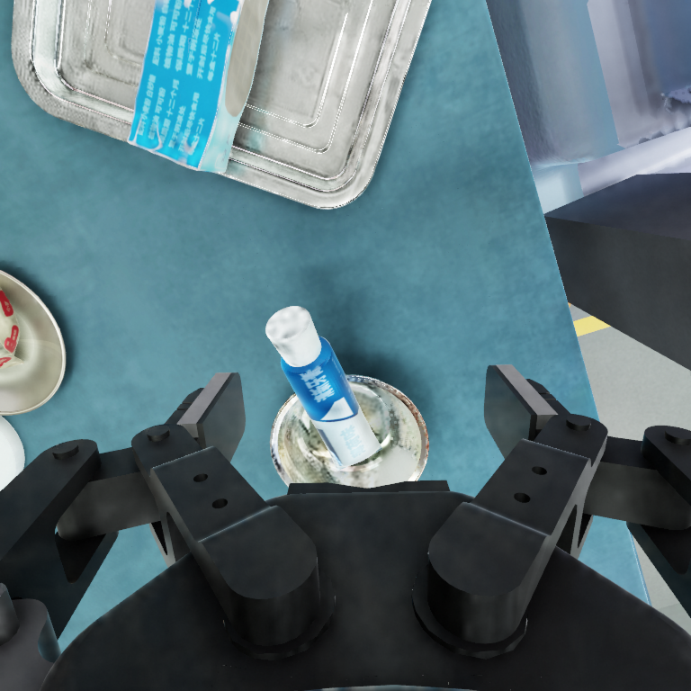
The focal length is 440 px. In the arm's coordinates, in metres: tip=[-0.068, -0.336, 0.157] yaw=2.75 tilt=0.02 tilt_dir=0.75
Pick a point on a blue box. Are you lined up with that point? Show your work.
Blue box: pixel (183, 37)
Going straight down, the gripper lands at: (359, 273)
Offset right in the picture: about -0.094 m
Offset up in the picture: about 0.146 m
Picture right, in the arm's axes = (cos(yaw), sin(yaw)) = (cos(2.75), sin(2.75)) = (-0.924, 0.382)
Picture up, in the arm's axes = (-sin(yaw), cos(yaw)) = (-0.382, -0.924)
Move = offset right * picture right + offset up * picture up = -0.094 * (-0.924, 0.382) + 0.146 * (-0.382, -0.924) = (0.031, -0.171) m
New position = tip + move = (-0.068, -0.336) + (0.031, -0.171) = (-0.037, -0.507) m
Length of the move = sqrt(0.031^2 + (-0.171)^2) = 0.174 m
Lined up (within 0.02 m)? 0.174 >= 0.02, so no
